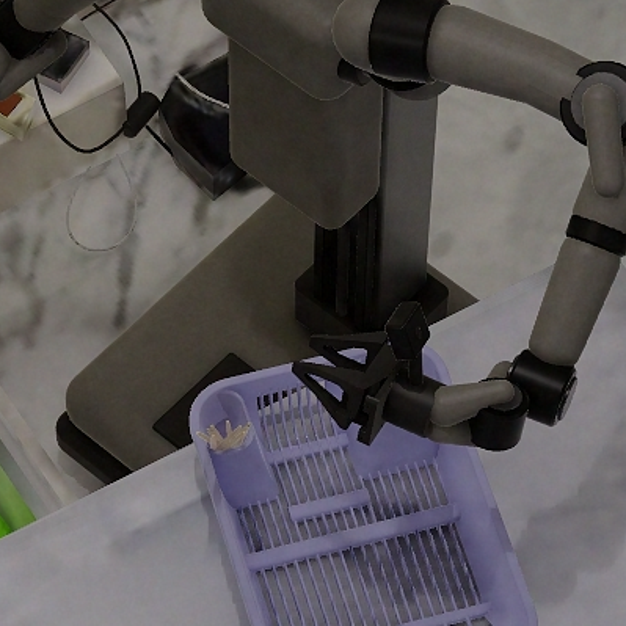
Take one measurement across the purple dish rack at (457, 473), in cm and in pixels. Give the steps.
Physical size ≈ 27.8 cm
Opposite edges: (227, 550), (484, 469)
Apparent size = √((484 − 227)² + (550 − 469)²) = 269 px
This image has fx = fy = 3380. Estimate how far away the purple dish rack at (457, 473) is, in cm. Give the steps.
Depth = focal length × physical size ÷ apparent size = 3380 × 27.8 ÷ 269 = 349.3 cm
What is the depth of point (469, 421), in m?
3.284
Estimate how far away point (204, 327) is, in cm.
431.9
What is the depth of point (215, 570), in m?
3.492
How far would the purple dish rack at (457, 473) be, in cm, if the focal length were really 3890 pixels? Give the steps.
Depth = focal length × physical size ÷ apparent size = 3890 × 27.8 ÷ 269 = 402.0 cm
